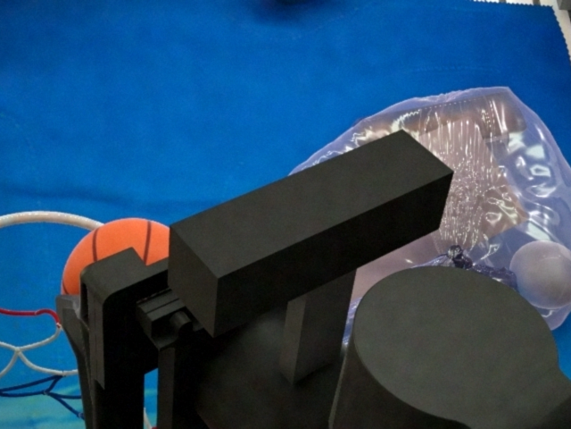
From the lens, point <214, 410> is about 376 millimetres away.
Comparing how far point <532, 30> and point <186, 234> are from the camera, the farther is point <532, 30>.
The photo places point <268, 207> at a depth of 319 millimetres.
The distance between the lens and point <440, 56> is 970 millimetres.
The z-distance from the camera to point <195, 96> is 856 millimetres.
